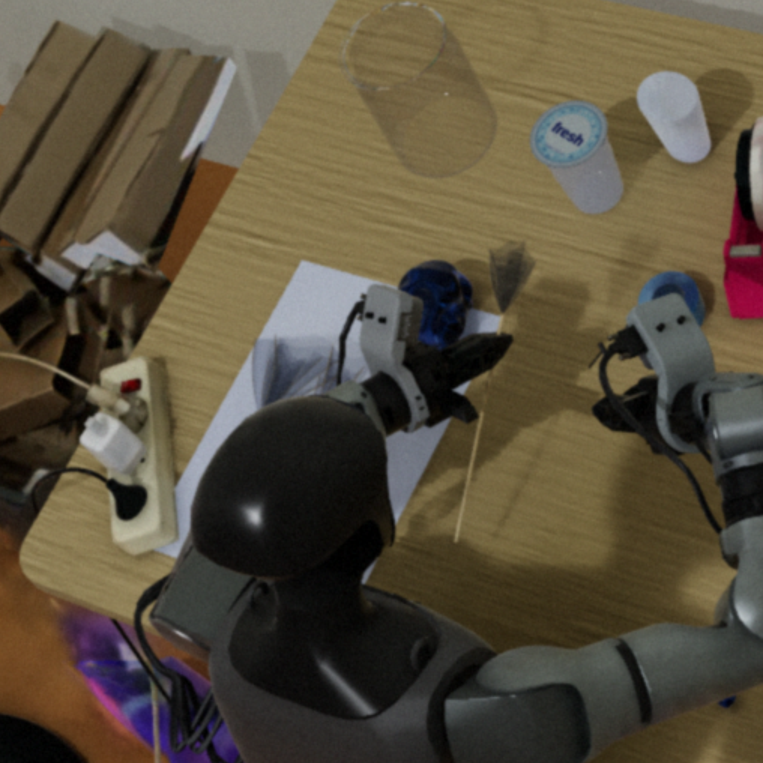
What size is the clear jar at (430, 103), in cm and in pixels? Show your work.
Actual size ≈ 17.2 cm
Edges: (372, 12), (471, 167)
Size in the image = √((471 - 372)² + (167 - 12)²) = 184 px
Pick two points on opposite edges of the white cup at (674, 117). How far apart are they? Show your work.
Actual size ≈ 5.1 cm
Edges: (655, 131), (701, 100)
Size in the image = √((701 - 655)² + (131 - 100)²) = 55 px
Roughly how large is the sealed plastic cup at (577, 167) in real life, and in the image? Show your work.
Actual size ≈ 10.7 cm
Edges: (560, 103), (589, 213)
Size in the image = √((589 - 560)² + (213 - 103)²) = 114 px
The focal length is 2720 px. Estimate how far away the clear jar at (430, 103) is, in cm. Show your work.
Depth = focal length · actual size / size in the image = 2720 · 17.2 / 184 = 254.3 cm
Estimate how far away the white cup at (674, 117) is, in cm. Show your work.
Depth = focal length · actual size / size in the image = 2720 · 5.1 / 55 = 252.2 cm
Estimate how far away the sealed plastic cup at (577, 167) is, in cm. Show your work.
Depth = focal length · actual size / size in the image = 2720 · 10.7 / 114 = 255.3 cm
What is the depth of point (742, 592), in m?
1.892
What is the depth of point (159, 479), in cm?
243.1
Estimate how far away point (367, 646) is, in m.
1.880
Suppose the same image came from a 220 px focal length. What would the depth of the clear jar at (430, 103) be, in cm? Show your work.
Depth = focal length · actual size / size in the image = 220 · 17.2 / 184 = 20.6 cm
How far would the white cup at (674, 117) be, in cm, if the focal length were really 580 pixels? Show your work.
Depth = focal length · actual size / size in the image = 580 · 5.1 / 55 = 53.8 cm
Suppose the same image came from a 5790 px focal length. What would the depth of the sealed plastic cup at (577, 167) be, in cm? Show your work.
Depth = focal length · actual size / size in the image = 5790 · 10.7 / 114 = 543.4 cm
